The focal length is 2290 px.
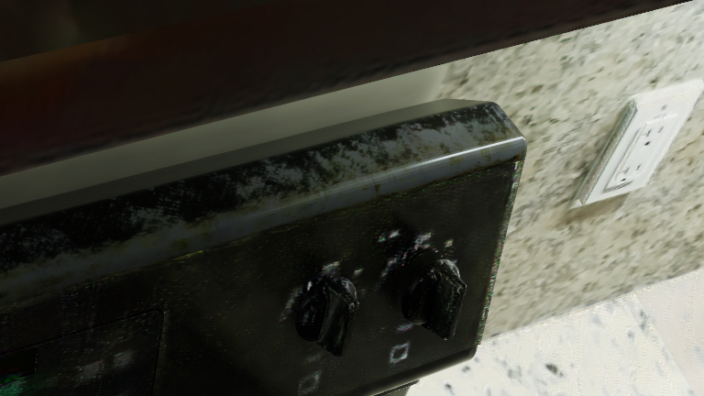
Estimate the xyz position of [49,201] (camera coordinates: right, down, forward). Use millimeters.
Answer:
(-163, 2, 1230)

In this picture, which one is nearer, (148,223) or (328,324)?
(148,223)

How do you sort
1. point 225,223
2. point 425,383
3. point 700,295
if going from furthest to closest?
point 700,295 → point 425,383 → point 225,223

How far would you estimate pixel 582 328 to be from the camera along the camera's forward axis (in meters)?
1.817

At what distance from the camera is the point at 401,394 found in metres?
1.520

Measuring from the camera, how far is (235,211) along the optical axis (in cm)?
124.5

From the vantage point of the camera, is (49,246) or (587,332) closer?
(49,246)

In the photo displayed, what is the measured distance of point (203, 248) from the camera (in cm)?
123.3

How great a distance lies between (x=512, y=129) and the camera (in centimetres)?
138.4

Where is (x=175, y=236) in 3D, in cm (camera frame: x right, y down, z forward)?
(-9.4, 2.1, 121.8)

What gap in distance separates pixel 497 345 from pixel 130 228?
2.019ft

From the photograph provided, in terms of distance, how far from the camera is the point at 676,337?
72.74 inches

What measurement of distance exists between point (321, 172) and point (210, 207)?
0.268 feet

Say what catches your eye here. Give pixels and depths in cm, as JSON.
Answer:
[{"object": "burner knob", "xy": [317, 322], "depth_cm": 132.0}]

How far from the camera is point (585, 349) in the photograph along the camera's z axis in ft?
5.907

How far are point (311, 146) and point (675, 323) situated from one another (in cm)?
63.6

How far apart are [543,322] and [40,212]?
68.8cm

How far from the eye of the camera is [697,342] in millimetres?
1853
